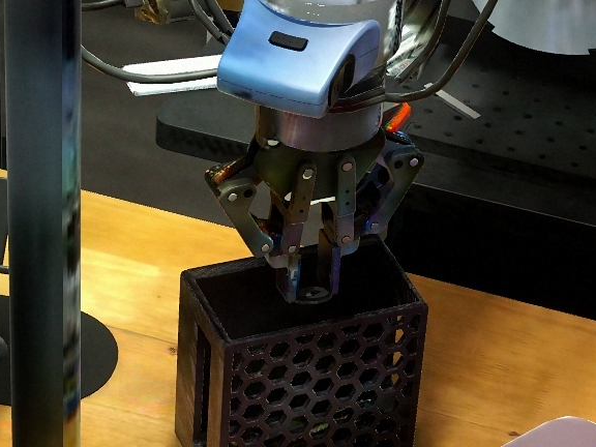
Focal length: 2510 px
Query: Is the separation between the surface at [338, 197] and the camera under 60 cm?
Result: Nope.
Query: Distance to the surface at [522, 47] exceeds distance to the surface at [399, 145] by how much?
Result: Approximately 49 cm.
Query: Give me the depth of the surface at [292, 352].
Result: Approximately 152 cm.
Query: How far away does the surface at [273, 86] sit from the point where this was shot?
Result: Approximately 136 cm.
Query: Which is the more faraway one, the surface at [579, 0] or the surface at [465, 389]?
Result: The surface at [579, 0].
